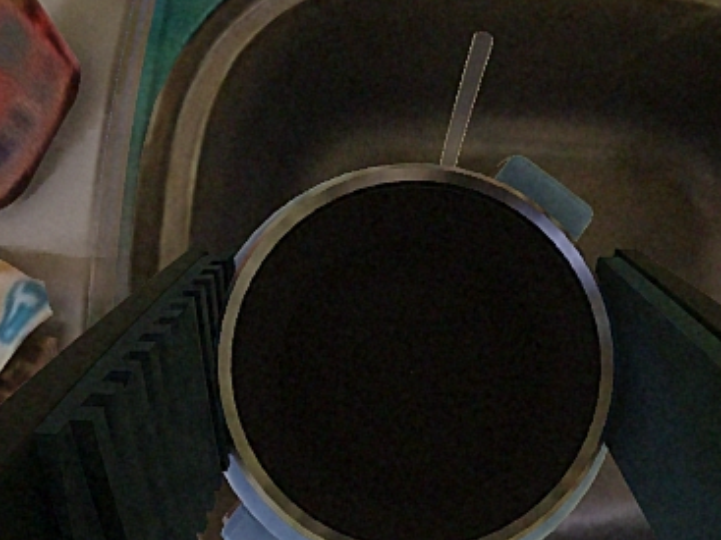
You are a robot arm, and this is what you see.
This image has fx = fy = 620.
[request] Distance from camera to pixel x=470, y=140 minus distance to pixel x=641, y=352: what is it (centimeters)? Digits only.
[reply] 33.4
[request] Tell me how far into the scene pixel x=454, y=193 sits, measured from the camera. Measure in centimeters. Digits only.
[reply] 7.6
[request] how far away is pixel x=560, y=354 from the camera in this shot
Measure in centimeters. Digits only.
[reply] 8.6
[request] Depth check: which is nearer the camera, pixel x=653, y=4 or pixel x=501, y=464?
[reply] pixel x=501, y=464
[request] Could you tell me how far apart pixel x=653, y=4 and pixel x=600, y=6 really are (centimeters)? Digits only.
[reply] 2.8
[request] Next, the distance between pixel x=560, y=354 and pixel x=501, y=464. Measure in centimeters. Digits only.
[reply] 2.2
